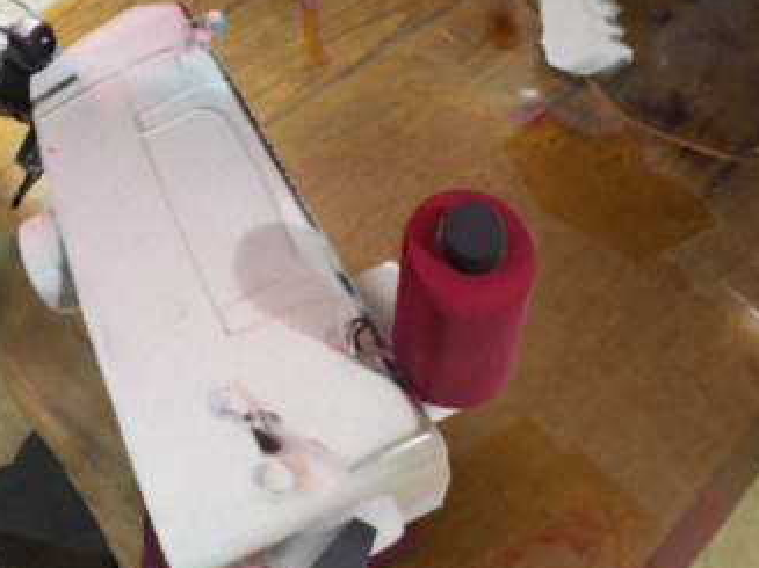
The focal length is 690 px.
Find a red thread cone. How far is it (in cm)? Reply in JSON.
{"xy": [476, 251], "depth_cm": 19.4}
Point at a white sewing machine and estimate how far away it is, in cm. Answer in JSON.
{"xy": [184, 184], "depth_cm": 31.4}
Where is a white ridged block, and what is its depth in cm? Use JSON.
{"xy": [590, 33], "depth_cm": 70.5}
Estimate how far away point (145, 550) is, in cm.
57.4
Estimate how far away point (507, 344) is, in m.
0.232
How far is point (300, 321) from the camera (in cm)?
29.2
